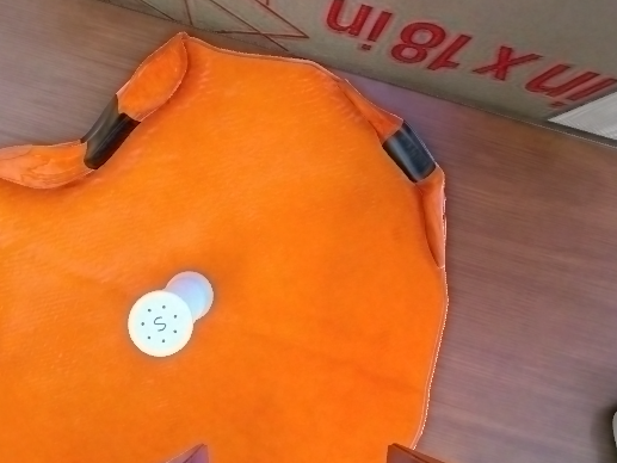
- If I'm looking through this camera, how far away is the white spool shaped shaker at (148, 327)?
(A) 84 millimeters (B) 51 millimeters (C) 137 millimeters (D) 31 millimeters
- C
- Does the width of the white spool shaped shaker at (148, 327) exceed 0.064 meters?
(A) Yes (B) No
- B
